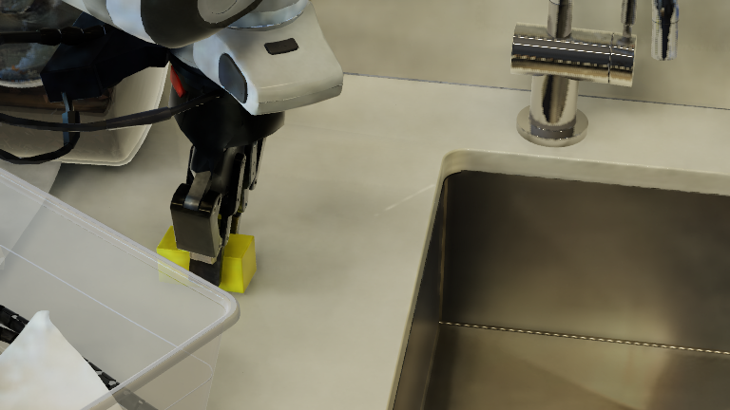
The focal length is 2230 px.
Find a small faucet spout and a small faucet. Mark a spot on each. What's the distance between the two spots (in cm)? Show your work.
Small faucet spout: pixel (664, 17), depth ≈ 147.3 cm
Small faucet: pixel (554, 108), depth ≈ 164.4 cm
Difference across the image ≈ 7.9 cm
Depth difference = 164.4 - 147.3 = 17.1 cm
Total distance = √(difference across the image² + depth difference²) = √(7.9² + 17.1²) = 18.8 cm
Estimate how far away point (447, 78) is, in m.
1.724
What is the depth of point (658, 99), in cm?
170.6
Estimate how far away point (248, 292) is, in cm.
149.7
